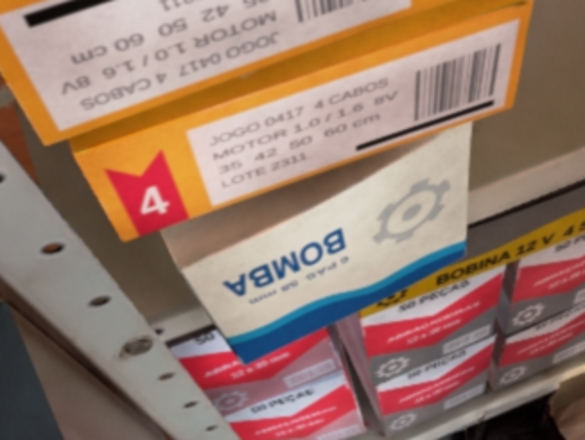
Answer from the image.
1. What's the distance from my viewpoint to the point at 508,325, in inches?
It's about 25.6 inches away.
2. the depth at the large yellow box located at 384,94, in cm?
Depth: 29.4 centimetres.
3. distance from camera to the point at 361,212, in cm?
Close to 33.4 centimetres.
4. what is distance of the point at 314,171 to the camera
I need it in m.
Close to 0.317 metres.
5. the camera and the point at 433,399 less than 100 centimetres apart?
Yes
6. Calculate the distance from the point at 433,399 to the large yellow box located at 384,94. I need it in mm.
They're about 487 millimetres apart.
